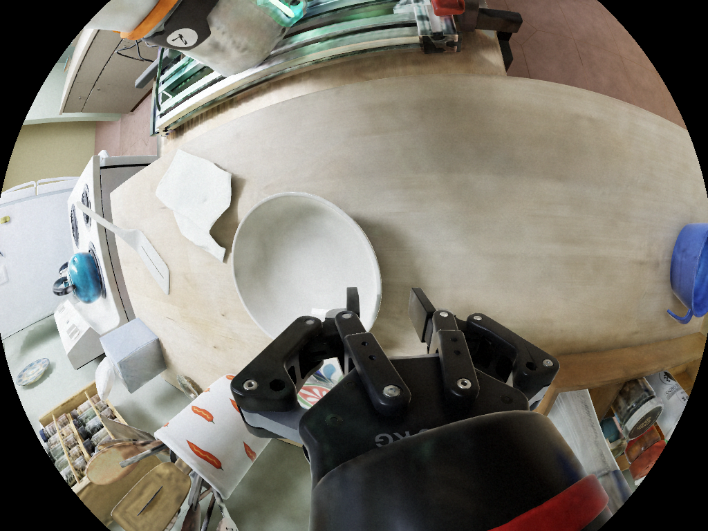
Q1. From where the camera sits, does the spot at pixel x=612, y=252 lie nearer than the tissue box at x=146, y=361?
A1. Yes

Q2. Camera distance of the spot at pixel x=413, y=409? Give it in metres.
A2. 0.069 m from the camera.

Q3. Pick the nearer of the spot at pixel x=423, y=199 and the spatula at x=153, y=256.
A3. Pretty sure it's the spot at pixel x=423, y=199.

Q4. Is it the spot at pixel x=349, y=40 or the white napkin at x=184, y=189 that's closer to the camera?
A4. The spot at pixel x=349, y=40, I think.

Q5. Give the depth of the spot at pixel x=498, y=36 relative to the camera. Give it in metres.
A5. Close to 0.171 m.

